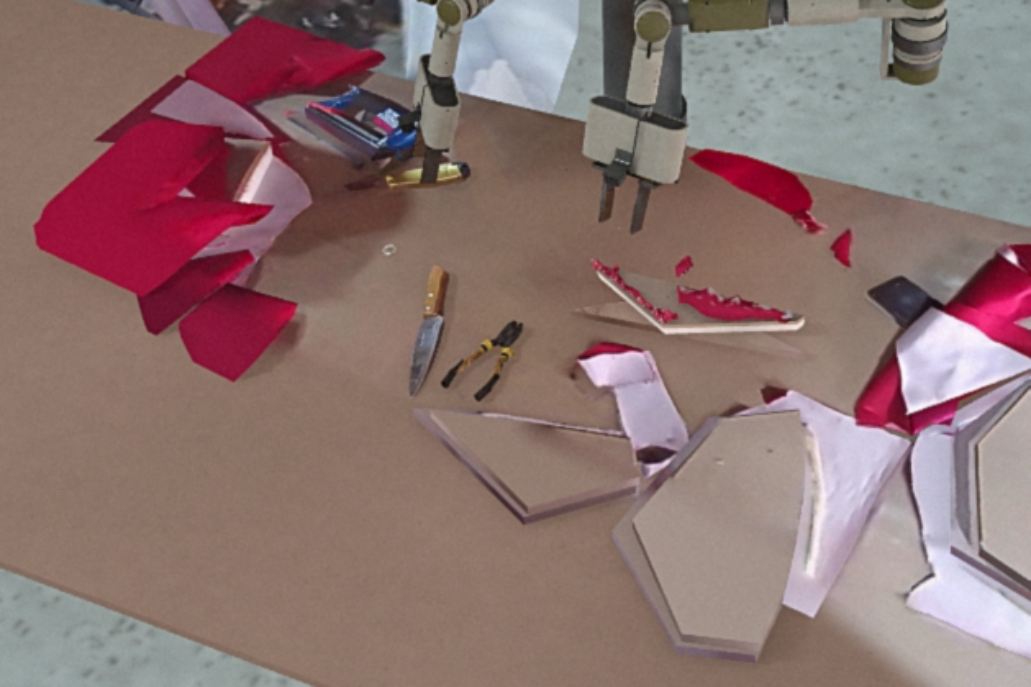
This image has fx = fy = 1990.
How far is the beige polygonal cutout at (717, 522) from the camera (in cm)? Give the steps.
Physical size ≈ 21.4 cm
Edge pixels: (637, 513), (798, 533)
Size in the image = sqrt((798 - 637)^2 + (533 - 513)^2) = 162 px
Depth = focal length * physical size / size in the image = 1990 * 21.4 / 162 = 262.9 cm
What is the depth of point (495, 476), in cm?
278.3
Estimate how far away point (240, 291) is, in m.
3.12
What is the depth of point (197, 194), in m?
3.30
